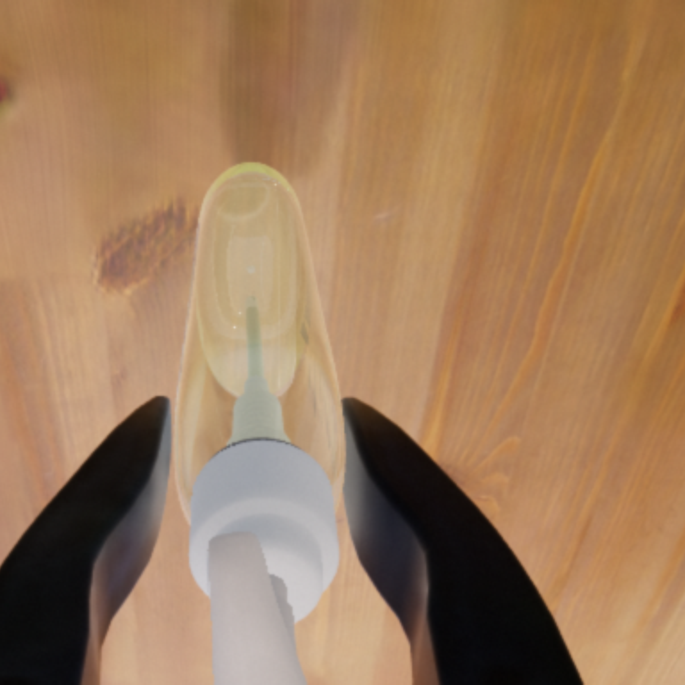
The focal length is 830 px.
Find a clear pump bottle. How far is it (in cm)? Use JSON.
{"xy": [270, 393], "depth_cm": 16.0}
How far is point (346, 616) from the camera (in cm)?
46.4
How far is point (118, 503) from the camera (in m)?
0.148
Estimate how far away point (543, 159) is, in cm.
30.0
